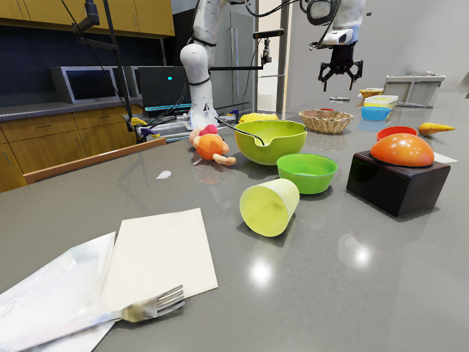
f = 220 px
How far away from the viewer does the gray crate near [409, 89] sit? Roughly is fine.
around 126 centimetres
What's the minimum gripper opening that fits around the yellow green cup near [269, 212]? Roughly is fine.
around 8 centimetres
how far between the wicker basket near [335, 123] and the yellow green cup near [269, 212]
Roughly is fine.
around 57 centimetres
how far between the fork near [139, 315] and the green round bowl near [316, 175]
Roughly is fine.
around 41 centimetres
